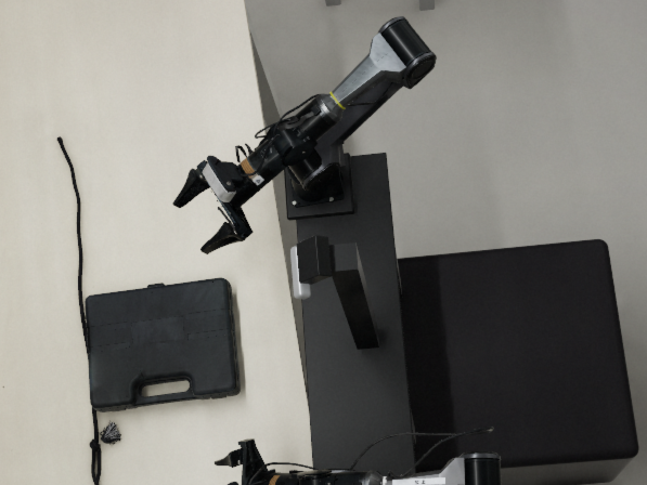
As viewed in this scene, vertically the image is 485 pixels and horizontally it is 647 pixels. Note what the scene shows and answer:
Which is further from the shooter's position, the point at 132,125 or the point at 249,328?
the point at 132,125

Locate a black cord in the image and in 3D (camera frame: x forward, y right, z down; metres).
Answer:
(95,446), at (2.261, -0.411, 0.369)

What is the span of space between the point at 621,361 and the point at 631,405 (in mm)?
87

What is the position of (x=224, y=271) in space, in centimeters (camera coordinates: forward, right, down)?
(235.8, -18.5, 5.4)

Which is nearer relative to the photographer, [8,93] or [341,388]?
[341,388]

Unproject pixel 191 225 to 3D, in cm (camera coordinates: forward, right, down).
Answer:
(239.2, -25.3, -3.2)

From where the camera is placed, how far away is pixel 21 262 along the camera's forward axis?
2.41m

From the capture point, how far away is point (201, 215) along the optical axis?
7.861ft

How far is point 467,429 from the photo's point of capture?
8.008ft

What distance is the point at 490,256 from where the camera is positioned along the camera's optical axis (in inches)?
100.05

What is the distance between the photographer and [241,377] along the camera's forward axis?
2294 millimetres

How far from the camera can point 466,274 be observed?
253.5 centimetres

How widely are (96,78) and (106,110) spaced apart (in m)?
0.08

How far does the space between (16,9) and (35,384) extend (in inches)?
31.28

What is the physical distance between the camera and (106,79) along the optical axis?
250.5cm

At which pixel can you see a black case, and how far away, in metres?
(176,318), 2.278 metres

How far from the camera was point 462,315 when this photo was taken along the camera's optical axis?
2.51 m

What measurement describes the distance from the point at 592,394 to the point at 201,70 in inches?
39.05

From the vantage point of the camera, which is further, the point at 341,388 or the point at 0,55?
the point at 0,55
